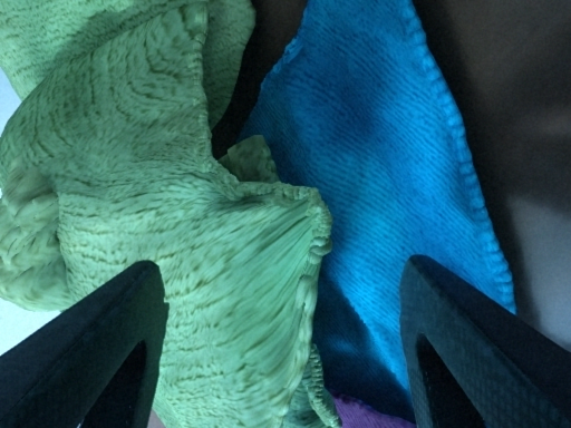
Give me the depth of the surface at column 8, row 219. 132 millimeters
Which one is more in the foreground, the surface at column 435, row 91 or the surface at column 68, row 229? the surface at column 435, row 91
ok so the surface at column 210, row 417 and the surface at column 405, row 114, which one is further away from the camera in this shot the surface at column 210, row 417
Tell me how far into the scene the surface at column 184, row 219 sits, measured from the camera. 105 millimeters
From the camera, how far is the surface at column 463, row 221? 95 millimeters
